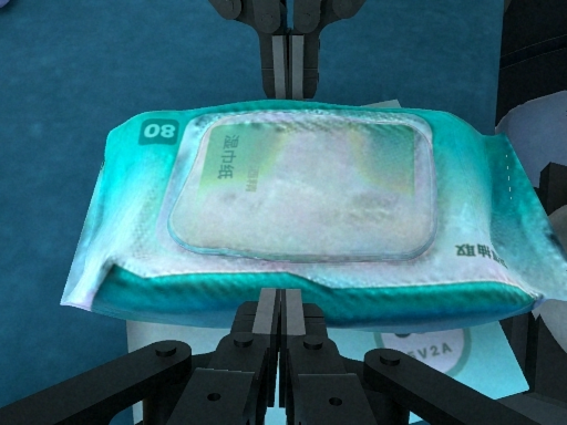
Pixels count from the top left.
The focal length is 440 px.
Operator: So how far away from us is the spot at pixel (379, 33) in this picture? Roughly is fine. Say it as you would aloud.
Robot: Forty-one centimetres
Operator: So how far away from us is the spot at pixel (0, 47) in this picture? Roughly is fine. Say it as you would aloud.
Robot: Forty-one centimetres
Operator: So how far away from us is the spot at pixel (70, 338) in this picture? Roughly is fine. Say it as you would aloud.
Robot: Twenty-nine centimetres
